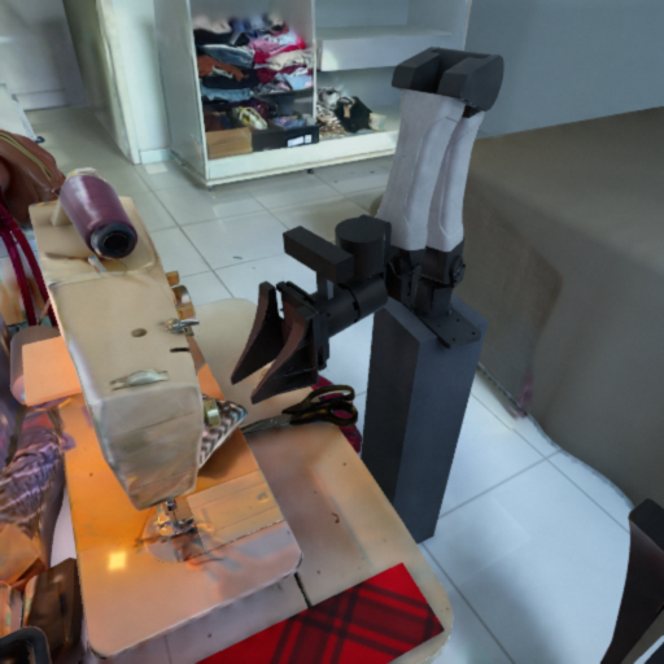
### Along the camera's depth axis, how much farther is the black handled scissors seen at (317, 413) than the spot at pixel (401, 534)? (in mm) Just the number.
123

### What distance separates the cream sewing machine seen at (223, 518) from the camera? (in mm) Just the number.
491

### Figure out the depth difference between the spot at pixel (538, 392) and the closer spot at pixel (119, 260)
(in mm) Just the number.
1045

